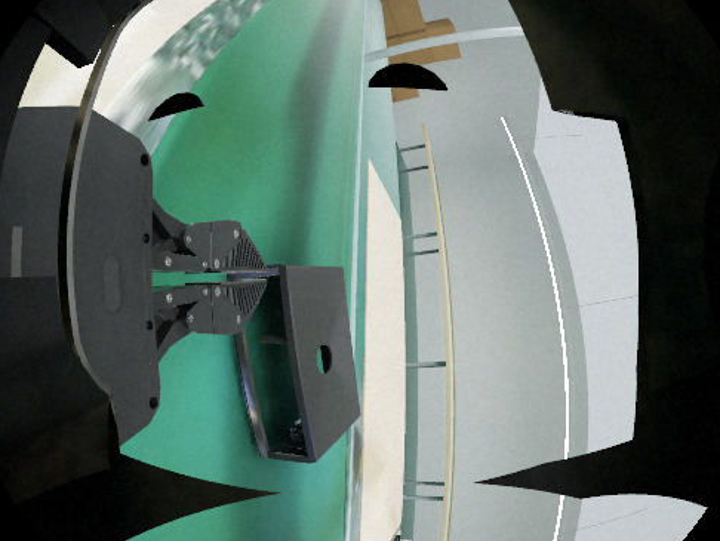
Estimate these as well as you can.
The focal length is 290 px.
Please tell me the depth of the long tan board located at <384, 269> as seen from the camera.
768 mm.
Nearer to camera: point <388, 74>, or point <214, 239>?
Point <388, 74>.
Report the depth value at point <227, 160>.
271 mm.
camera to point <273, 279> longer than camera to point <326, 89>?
No.
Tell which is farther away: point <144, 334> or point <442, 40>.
Point <442, 40>.
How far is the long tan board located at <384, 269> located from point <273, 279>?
467 mm.
